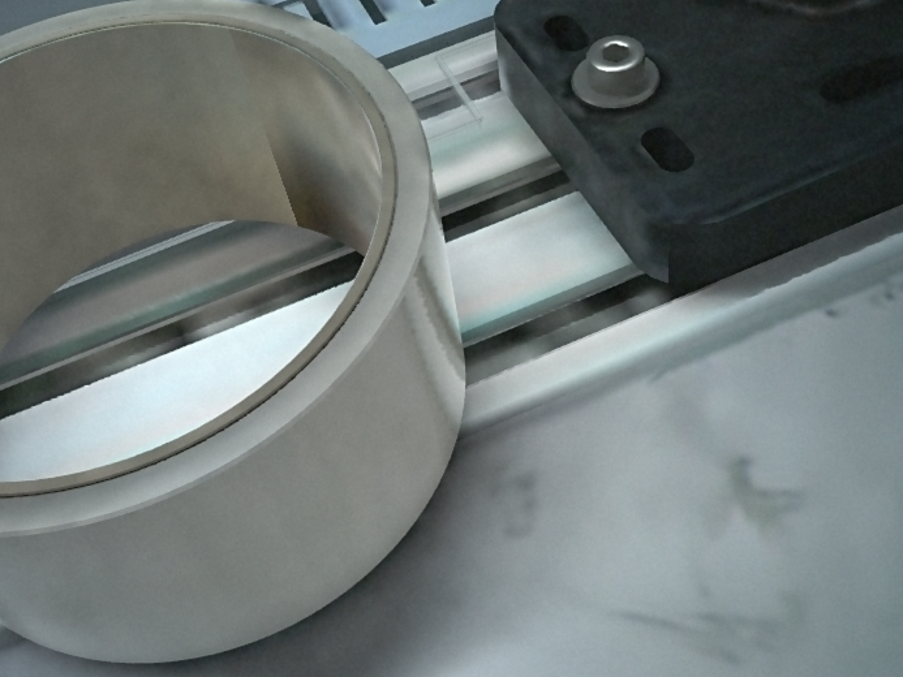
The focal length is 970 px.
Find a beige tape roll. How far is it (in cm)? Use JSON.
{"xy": [149, 555], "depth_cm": 10.7}
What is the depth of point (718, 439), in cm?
14.4
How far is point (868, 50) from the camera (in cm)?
16.7
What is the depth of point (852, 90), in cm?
16.9
